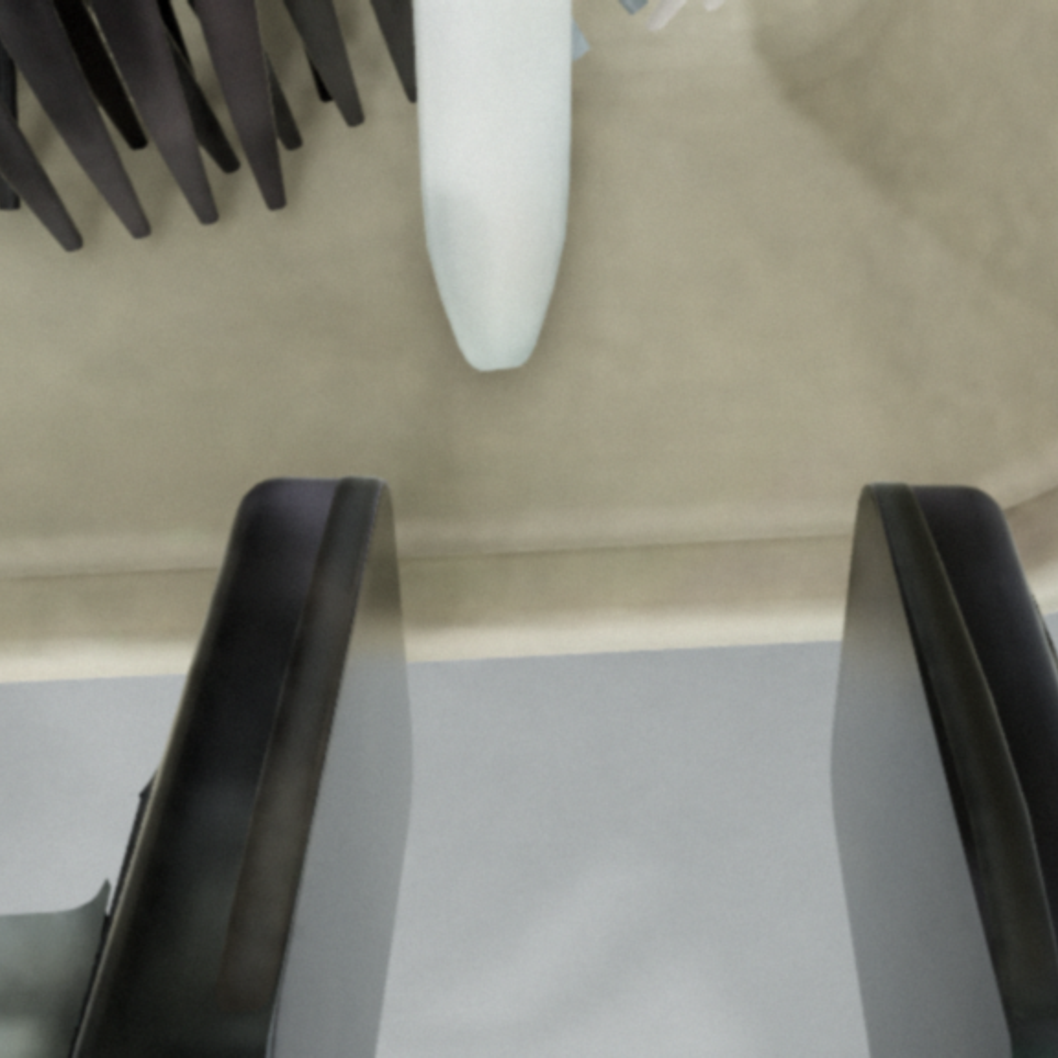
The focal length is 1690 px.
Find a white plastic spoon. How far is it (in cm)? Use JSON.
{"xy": [518, 201], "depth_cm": 12.1}
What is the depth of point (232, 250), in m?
0.14
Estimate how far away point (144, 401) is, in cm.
13.8
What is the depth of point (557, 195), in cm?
12.2
